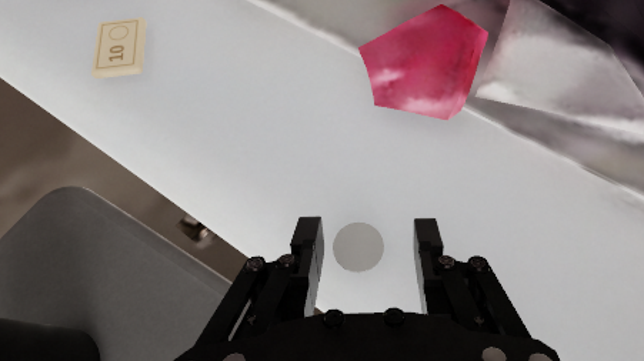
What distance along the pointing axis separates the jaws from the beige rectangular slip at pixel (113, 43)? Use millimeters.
About 106 mm.
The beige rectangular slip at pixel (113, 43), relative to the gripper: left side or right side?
Left.
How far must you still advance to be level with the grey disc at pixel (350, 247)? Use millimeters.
About 18 mm.
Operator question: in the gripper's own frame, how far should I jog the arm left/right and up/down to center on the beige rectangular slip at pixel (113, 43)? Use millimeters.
141 mm to the left, then 52 mm up.
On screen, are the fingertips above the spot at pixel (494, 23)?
No.
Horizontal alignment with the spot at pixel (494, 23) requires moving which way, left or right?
Right.
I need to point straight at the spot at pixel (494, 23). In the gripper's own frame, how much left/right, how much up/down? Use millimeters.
71 mm to the right, then 60 mm up.
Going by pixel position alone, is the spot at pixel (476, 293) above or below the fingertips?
Below.
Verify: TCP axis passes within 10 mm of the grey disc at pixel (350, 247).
No.
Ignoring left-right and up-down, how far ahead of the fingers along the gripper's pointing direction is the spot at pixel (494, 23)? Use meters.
About 0.121 m.
